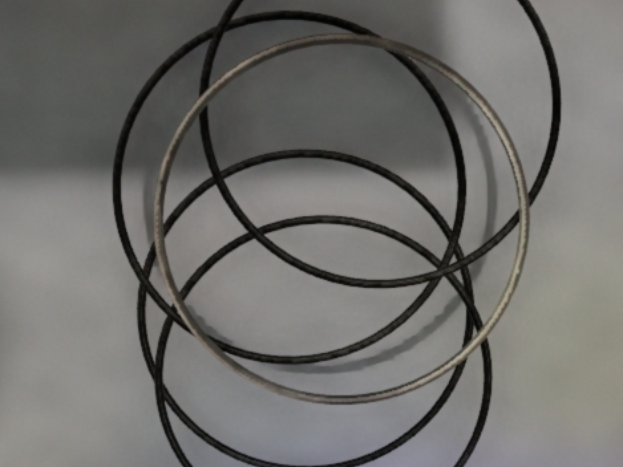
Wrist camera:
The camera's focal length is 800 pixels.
1. how about the dark wire rings at (334, 219), is it farther than 60 mm from the camera
Reply YES or NO.
YES
2. So is the silver wire ring at (486, 327) further from the camera than 280 mm, would you say? Reply YES or NO.
NO
3. how far away is the spot at (605, 340) from the camera in this shot
The camera is 144 mm from the spot at (605, 340).
4. How far do you reckon the dark wire rings at (334, 219) is from the silver wire ring at (486, 327)?
Approximately 32 mm.
5. The spot at (421, 24) is how far from the camera?
About 134 mm.
6. From the camera, how far is the spot at (427, 121)?
I'd estimate 137 mm.
7. Quick one: depth of the spot at (367, 97)?
That's 136 mm.
